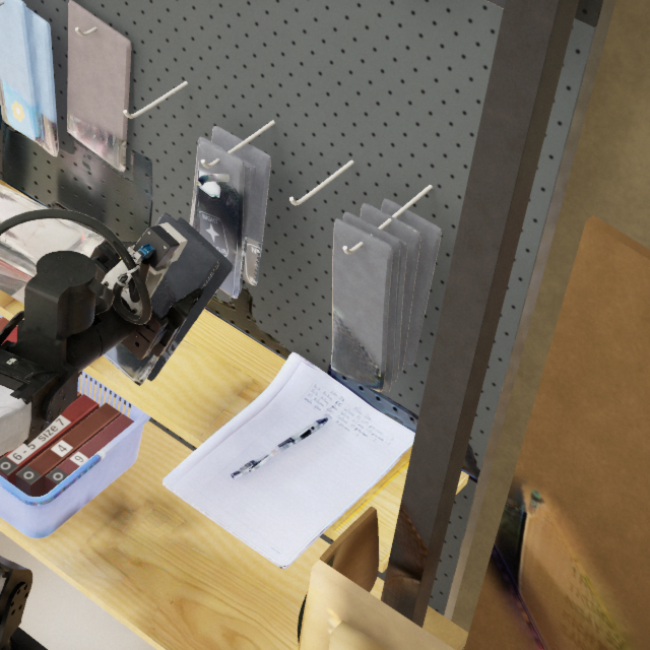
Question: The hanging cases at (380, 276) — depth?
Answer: ~4.7 feet

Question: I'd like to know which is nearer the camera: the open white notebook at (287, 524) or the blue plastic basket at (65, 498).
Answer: the open white notebook

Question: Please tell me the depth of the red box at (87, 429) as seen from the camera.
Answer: ~6.5 feet

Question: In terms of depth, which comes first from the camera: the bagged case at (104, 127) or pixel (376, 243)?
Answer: pixel (376, 243)

